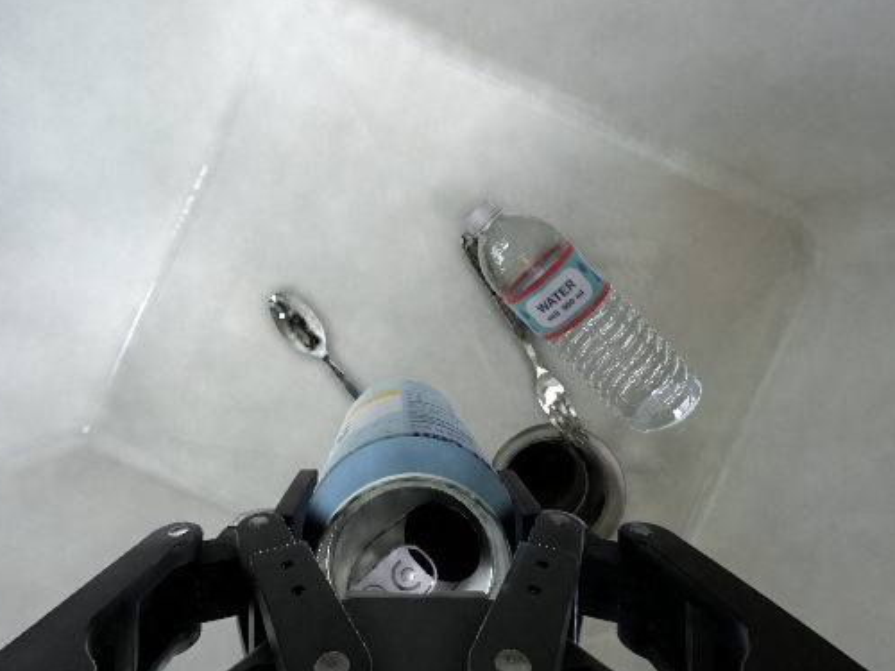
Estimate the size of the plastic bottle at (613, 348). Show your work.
True span ≈ 18.5 cm
Edge pixels: (487, 220), (683, 420)
Apparent span = √((683 − 487)² + (420 − 220)²) = 280 px
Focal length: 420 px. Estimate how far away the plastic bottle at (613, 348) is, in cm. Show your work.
Depth = focal length × true span / apparent span = 420 × 18.5 / 280 = 27.8 cm
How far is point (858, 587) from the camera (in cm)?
22.4
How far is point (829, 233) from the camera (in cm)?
31.0
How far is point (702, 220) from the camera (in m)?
0.326
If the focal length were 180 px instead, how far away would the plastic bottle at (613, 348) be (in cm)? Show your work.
Depth = focal length × true span / apparent span = 180 × 18.5 / 280 = 11.9 cm
